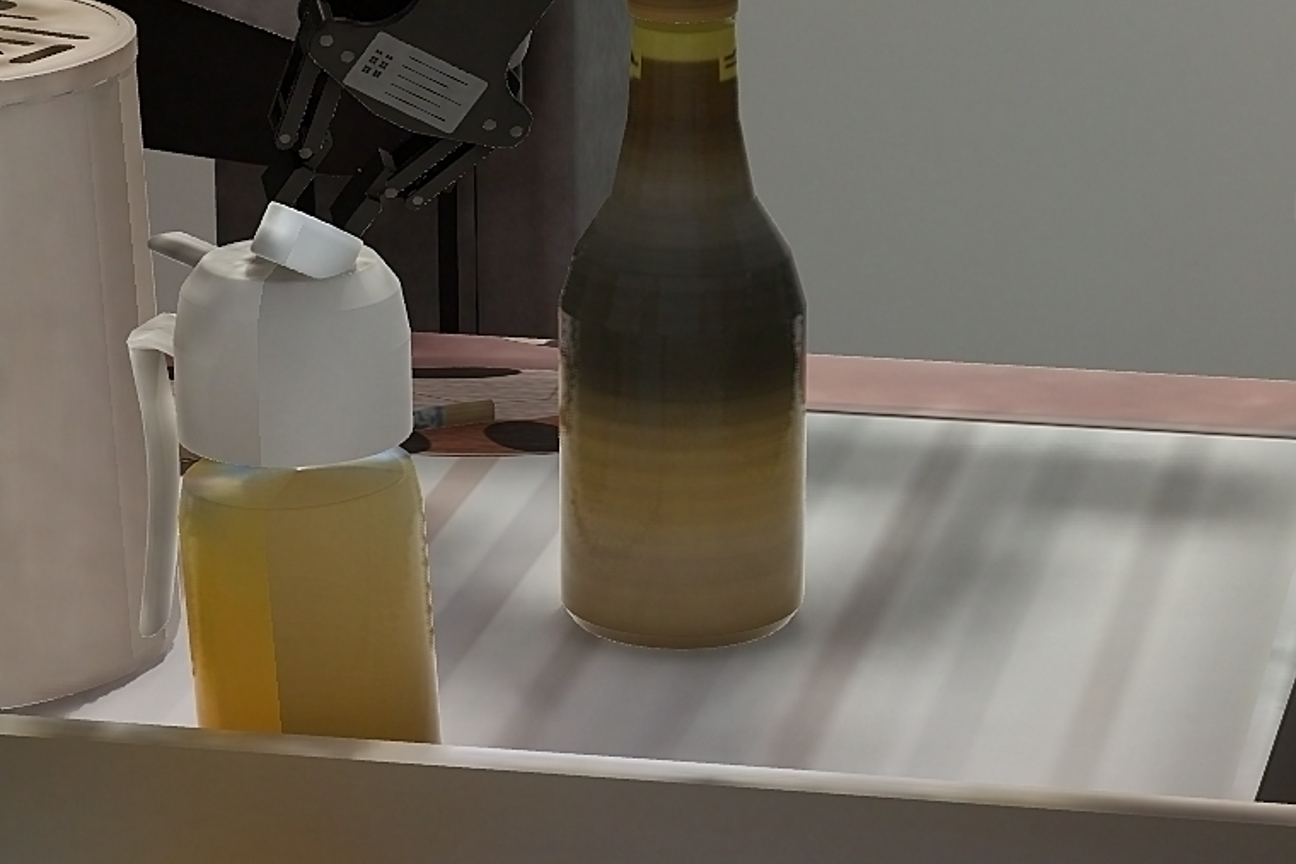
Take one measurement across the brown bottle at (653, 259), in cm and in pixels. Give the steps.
Actual size ≈ 7.1 cm
Edges: (571, 259), (794, 259)
Apparent size = 794 − 571 = 223 px
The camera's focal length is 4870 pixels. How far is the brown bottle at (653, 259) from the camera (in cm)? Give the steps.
Depth = focal length × actual size / apparent size = 4870 × 7.1 / 223 = 155.1 cm
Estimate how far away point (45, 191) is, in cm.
146.8
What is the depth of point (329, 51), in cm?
165.8
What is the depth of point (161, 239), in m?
1.37
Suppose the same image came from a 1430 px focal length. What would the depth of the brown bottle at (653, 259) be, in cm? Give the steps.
Depth = focal length × actual size / apparent size = 1430 × 7.1 / 223 = 45.5 cm
